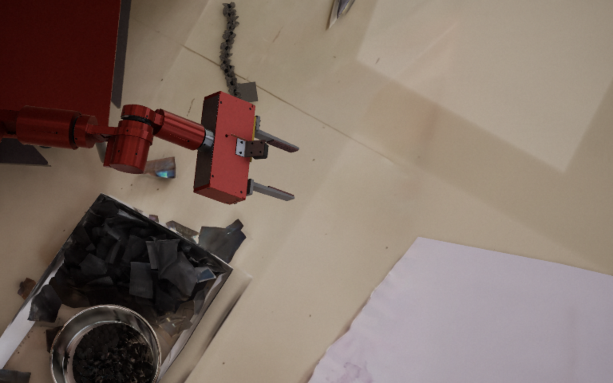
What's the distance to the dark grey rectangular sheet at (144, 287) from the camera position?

2.92 m

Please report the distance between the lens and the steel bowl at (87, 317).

2.91 m

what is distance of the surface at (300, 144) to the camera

3.08 m

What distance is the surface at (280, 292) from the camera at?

2.97 m

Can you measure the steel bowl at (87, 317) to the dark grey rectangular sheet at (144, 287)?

0.12 m

